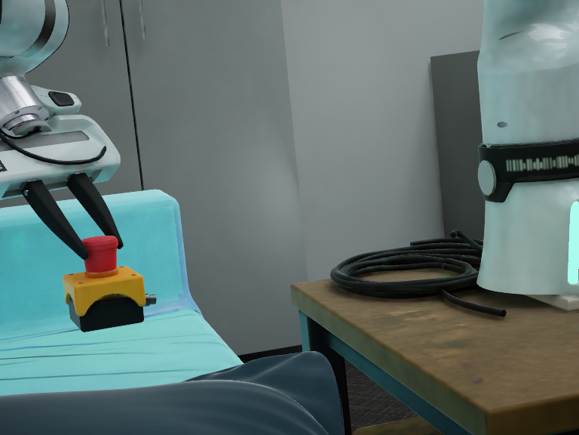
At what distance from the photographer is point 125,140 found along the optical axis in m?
2.739

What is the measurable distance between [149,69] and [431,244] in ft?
5.510

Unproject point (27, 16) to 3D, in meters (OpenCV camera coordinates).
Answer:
(-0.280, -0.214, 1.071)

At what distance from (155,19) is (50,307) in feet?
4.368

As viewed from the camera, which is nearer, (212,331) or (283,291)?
(212,331)

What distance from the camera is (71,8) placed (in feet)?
8.748

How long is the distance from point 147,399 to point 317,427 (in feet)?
0.391

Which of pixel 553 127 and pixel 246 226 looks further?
pixel 246 226

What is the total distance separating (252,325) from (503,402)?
2227mm

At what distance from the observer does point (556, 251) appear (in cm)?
92.3

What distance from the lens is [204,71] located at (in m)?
2.780

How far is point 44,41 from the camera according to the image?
1116 mm

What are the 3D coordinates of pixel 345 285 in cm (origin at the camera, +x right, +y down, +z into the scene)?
(6.0, 7.3, 107.3)

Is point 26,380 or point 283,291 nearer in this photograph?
point 26,380

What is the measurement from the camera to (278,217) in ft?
9.445

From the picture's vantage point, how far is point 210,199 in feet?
9.252

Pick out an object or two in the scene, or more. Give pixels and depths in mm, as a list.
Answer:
- coiled black cable (405, 257): 1184 mm
- yellow emergency stop box (105, 293): 1059 mm

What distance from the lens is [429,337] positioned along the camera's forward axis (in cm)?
87.3
